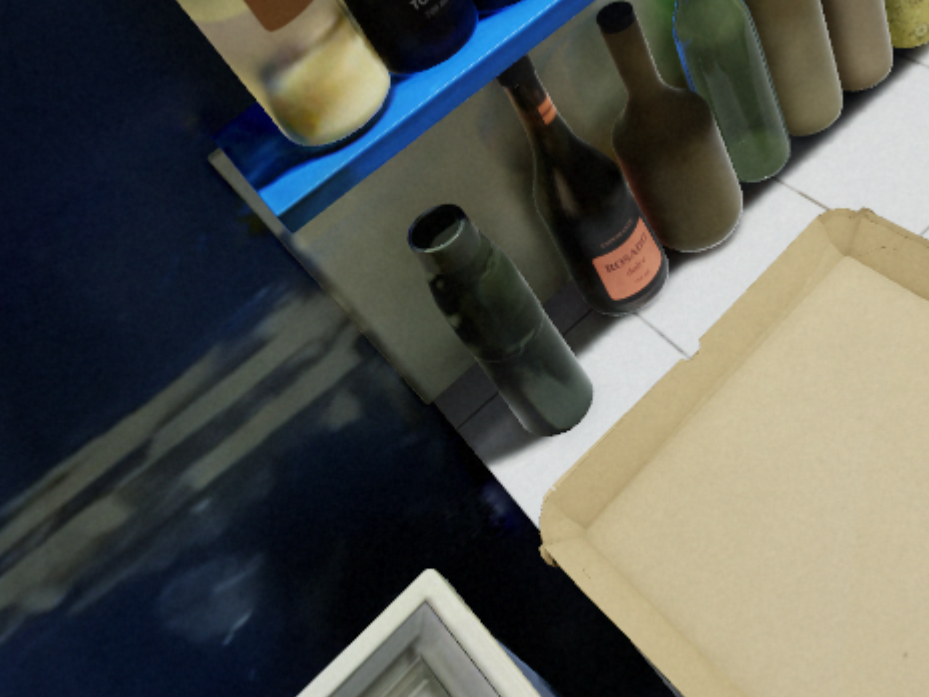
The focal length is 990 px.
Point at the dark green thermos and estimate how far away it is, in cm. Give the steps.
Position in the image: (527, 383)
Edges: (477, 362), (546, 313)
Apparent size = √((546 - 477)² + (362 - 313)²) = 85 px
Physical size ≈ 7.0 cm
Distance from the camera = focal length · physical size / apparent size = 990 · 7.0 / 85 = 81.5 cm
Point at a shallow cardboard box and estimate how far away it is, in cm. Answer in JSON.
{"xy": [761, 569], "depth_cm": 66.9}
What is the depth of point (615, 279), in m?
0.91
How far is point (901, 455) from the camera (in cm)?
68.5
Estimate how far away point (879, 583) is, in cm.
63.5
